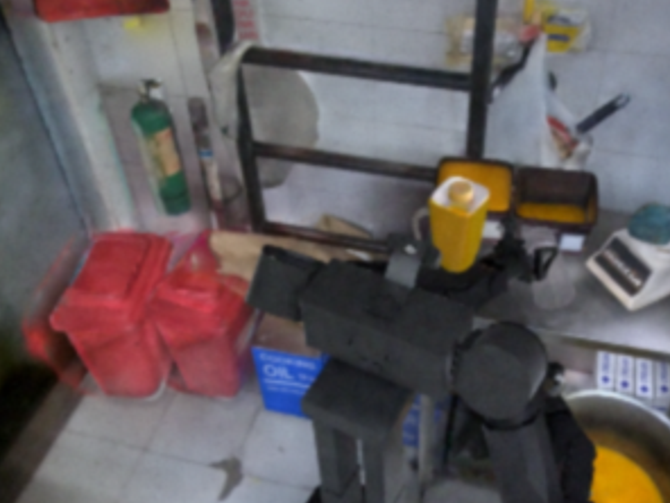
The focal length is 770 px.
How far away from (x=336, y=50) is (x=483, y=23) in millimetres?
528

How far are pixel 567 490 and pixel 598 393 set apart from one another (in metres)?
0.553

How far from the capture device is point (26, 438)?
8.430 feet

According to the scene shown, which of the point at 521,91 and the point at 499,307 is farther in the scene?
the point at 521,91

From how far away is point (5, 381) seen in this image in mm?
2449

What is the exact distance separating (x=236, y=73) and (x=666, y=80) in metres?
1.083

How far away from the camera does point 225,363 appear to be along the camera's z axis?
249.4cm

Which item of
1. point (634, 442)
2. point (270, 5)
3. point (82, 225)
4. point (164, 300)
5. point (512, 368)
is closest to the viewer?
point (512, 368)

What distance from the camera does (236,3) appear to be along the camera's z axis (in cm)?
202.7

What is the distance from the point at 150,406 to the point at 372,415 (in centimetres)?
163.5

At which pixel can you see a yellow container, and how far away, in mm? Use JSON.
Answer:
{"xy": [451, 236], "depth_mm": 1703}

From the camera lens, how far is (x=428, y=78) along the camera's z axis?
1.835m

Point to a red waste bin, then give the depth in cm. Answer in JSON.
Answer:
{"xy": [143, 365], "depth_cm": 253.1}

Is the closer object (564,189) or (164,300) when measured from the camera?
(564,189)

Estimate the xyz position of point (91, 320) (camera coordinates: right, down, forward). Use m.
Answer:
(-0.732, 0.207, 2.361)

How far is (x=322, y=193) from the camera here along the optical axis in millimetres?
2491

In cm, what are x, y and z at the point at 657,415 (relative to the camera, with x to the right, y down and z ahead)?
(75.4, 38.3, 178.3)

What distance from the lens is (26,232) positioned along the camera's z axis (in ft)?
7.932

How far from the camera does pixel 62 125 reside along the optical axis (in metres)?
2.460

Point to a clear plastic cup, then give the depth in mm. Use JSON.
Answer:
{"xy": [557, 277], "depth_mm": 1638}
